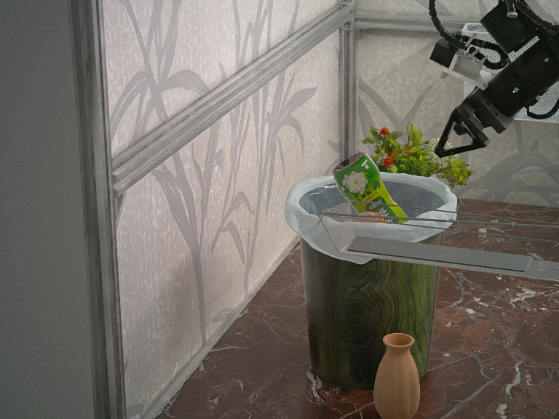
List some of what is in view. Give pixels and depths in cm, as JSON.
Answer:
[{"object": "clear container", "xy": [431, 242], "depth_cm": 151.9}, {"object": "orange brown container", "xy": [390, 402], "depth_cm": 184.3}]

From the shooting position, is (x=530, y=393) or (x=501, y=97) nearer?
(x=501, y=97)

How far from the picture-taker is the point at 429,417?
6.185ft

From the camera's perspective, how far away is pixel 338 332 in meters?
1.935

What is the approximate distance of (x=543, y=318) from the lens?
2.195 m

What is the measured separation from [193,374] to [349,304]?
278 mm

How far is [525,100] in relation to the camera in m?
1.785

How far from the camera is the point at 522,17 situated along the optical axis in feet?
5.736

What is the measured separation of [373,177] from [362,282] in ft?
0.578

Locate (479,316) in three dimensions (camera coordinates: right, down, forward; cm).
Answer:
(33.2, 17.8, 220.2)

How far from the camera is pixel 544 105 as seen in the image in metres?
2.675

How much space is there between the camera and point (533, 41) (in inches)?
99.74

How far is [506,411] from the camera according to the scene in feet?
6.235

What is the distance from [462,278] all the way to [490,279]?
0.049m

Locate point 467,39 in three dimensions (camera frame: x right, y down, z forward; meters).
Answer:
(0.256, -0.231, 1.801)

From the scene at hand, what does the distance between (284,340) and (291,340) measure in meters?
0.011

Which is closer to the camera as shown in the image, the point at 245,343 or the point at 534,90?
the point at 534,90

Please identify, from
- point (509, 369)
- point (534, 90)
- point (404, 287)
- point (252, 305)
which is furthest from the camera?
point (252, 305)
